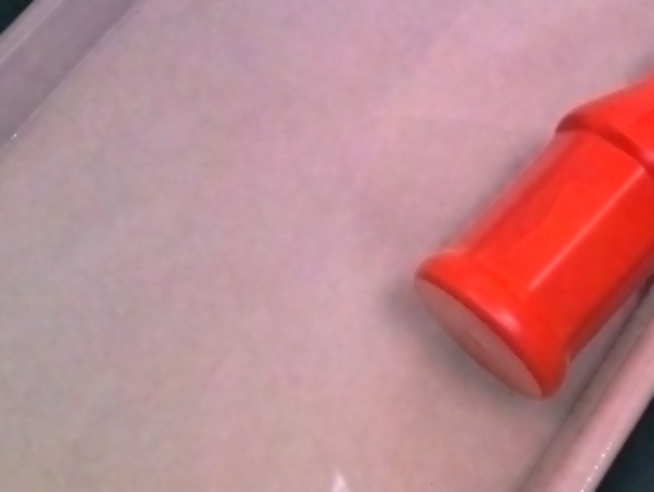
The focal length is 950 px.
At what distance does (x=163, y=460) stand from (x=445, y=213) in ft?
0.219

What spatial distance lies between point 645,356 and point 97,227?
11.0 cm

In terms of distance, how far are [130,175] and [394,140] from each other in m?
0.054

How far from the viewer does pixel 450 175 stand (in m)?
0.179

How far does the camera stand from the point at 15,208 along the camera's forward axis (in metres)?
0.204

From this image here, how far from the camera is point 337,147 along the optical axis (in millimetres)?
188

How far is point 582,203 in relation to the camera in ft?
0.459

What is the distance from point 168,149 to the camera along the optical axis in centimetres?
20.0

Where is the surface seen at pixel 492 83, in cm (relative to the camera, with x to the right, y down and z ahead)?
(3.3, -3.2, 18.7)

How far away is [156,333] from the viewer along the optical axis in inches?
7.08

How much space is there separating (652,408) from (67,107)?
136 mm

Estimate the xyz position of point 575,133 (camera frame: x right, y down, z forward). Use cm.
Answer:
(3.9, -1.8, 14.8)

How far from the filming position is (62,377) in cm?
18.1

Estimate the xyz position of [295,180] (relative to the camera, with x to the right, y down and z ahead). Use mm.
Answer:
(-6, -12, 186)

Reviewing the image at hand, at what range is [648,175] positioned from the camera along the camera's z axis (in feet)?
0.459

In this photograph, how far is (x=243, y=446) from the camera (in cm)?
16.5
